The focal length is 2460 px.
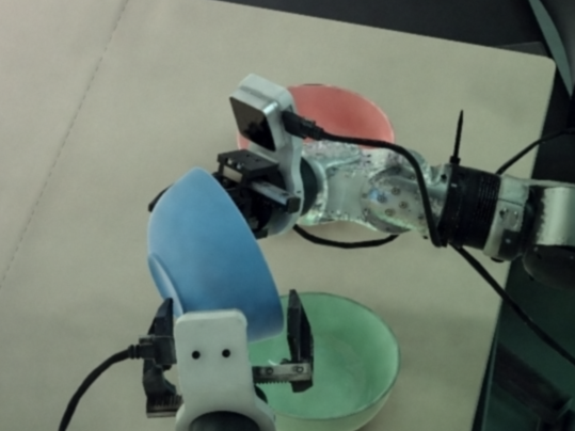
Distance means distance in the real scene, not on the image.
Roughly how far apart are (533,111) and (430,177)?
321 mm

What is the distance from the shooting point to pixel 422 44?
223.5 cm

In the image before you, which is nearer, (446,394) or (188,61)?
(446,394)

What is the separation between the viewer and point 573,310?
3.070 meters

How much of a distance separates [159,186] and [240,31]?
216 millimetres

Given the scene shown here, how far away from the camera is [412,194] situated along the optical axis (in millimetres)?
1854

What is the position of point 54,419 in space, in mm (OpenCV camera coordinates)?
(-180, 158, 1900)

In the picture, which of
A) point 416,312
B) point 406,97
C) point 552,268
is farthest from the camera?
point 406,97

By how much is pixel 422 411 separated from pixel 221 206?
0.324 metres

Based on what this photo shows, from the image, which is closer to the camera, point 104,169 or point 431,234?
point 431,234

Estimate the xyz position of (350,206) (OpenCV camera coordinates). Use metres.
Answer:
(0.048, -0.007, 1.865)

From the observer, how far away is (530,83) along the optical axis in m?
2.202

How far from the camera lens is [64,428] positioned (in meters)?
1.615

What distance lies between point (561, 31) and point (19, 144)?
33.33 inches

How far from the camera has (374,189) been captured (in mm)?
1858

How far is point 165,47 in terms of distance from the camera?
221.9 centimetres

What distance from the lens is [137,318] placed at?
198.0 centimetres

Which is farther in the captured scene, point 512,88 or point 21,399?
point 512,88

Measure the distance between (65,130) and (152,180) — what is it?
9.8cm

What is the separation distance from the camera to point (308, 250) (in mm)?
2042

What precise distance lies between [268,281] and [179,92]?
527mm

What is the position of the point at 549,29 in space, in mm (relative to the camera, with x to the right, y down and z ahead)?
(369, -262, 3458)

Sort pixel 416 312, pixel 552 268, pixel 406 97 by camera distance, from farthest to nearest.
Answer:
1. pixel 406 97
2. pixel 416 312
3. pixel 552 268
